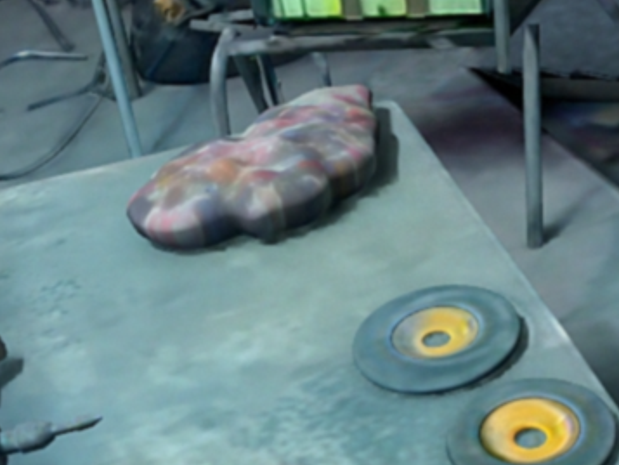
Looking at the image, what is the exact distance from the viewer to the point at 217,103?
1.423 meters

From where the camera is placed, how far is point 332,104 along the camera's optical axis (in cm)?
86.5

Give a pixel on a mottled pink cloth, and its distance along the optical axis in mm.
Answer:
(333, 134), 816 mm

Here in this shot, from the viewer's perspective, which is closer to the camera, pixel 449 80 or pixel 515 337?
pixel 515 337

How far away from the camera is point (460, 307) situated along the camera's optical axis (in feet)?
2.142

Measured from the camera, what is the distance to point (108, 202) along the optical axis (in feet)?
2.883

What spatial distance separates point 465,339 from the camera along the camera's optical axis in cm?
62.9

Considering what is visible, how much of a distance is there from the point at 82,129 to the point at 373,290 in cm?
137.4

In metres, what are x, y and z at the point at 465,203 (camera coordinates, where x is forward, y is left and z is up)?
(0.776, -0.106, 0.019)

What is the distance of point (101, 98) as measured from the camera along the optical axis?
81.88 inches

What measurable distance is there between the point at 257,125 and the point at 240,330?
20.1 centimetres

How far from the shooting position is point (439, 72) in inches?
74.32

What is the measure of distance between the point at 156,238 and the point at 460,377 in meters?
0.274

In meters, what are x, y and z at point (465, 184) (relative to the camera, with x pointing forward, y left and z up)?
(1.543, -0.210, 0.064)

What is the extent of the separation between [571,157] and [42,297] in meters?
0.956

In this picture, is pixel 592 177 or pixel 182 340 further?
pixel 592 177

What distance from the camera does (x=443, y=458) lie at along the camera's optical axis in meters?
0.559

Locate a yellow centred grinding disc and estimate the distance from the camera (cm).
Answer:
(495, 458), 53.9 cm

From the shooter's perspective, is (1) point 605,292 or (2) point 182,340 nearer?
(2) point 182,340
